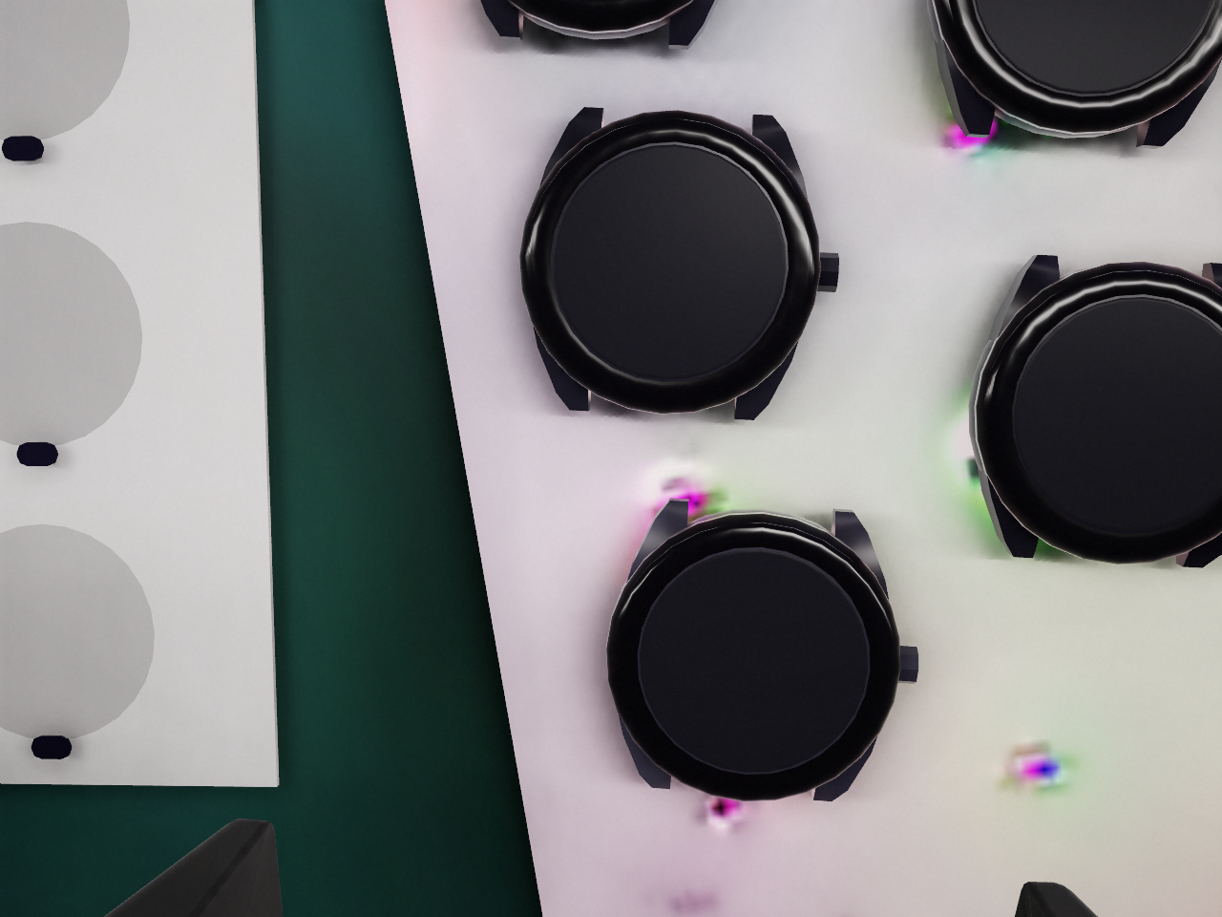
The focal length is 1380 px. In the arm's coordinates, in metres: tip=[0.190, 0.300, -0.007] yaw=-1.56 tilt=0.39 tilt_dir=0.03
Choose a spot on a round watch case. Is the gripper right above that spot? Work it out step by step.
Round watch case: at (748, 692)
Where the gripper would land: (661, 662)
Offset right in the image ~ 0.012 m
Offset up in the image ~ -0.003 m
Image right, in the arm's axes = (cos(yaw), sin(yaw)) = (cos(-1.56), sin(-1.56)) = (0.011, -1.000)
Image up, in the arm's axes = (-sin(yaw), cos(yaw)) = (1.000, 0.011)
Move = offset right * image right + offset up * image up = 0.012 * (0.011, -1.000) + (-0.003) * (1.000, 0.011) = (-0.003, -0.012) m
Goal = tip + move = (0.190, 0.300) + (-0.003, -0.012) = (0.187, 0.288) m
Length of the move = sqrt((-0.003)**2 + (-0.012)**2) = 0.012 m
Lined up (within 0.02 m)? 0.012 < 0.02, so yes
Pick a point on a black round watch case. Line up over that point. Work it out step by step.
Black round watch case: at (698, 230)
Where the gripper would land: (661, 662)
Offset right in the image ~ 0.002 m
Offset up in the image ~ 0.058 m
Image right, in the arm's axes = (cos(yaw), sin(yaw)) = (cos(-1.56), sin(-1.56)) = (0.011, -1.000)
Image up, in the arm's axes = (-sin(yaw), cos(yaw)) = (1.000, 0.011)
Move = offset right * image right + offset up * image up = 0.002 * (0.011, -1.000) + 0.058 * (1.000, 0.011) = (0.058, -0.001) m
Goal = tip + move = (0.190, 0.300) + (0.058, -0.001) = (0.248, 0.299) m
Length of the move = sqrt(0.058**2 + (-0.001)**2) = 0.058 m
Lined up already (within 0.02 m)? 0.058 >= 0.02, so no
